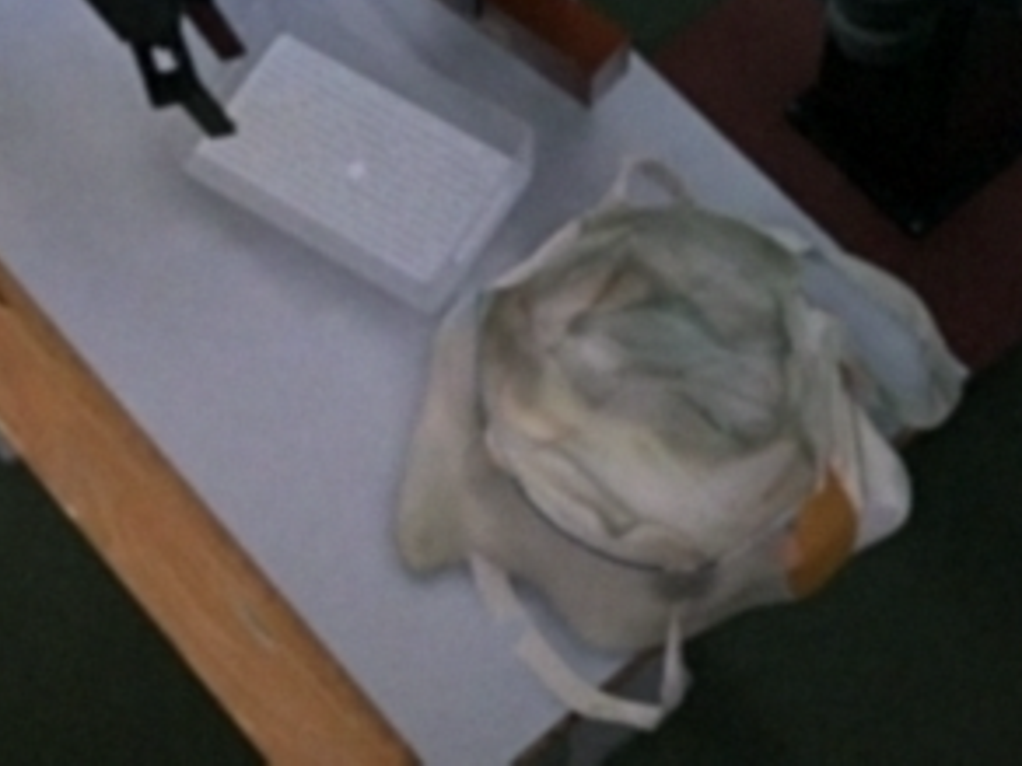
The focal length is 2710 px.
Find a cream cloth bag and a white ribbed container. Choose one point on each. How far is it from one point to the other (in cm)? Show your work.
Cream cloth bag: at (743, 470), depth ≈ 199.9 cm
White ribbed container: at (316, 141), depth ≈ 219.1 cm
Gap across the image ≈ 38.8 cm
Depth gap = 219.1 - 199.9 = 19.2 cm
Distance = sqrt(gap across the image^2 + depth gap^2) = sqrt(38.8^2 + 19.2^2) = 43.3 cm
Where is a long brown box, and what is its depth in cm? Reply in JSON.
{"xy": [575, 29], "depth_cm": 207.0}
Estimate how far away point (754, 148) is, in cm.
278.9
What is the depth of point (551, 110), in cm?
217.5
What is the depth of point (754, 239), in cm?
201.7
